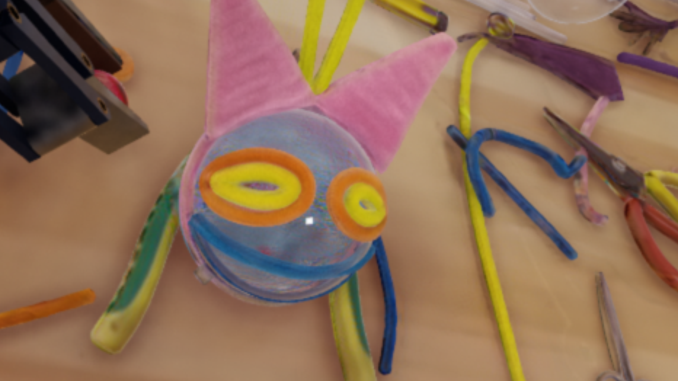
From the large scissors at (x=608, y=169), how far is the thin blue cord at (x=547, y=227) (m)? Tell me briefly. Roughly 0.079 meters in a straight line.
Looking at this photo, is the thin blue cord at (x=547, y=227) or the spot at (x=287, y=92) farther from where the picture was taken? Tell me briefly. The thin blue cord at (x=547, y=227).
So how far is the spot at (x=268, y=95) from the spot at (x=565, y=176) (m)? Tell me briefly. I'd say 0.251 meters.
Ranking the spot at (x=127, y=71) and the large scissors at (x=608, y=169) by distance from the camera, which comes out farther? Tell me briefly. The large scissors at (x=608, y=169) sits farther back.
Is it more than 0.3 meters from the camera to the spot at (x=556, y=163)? yep
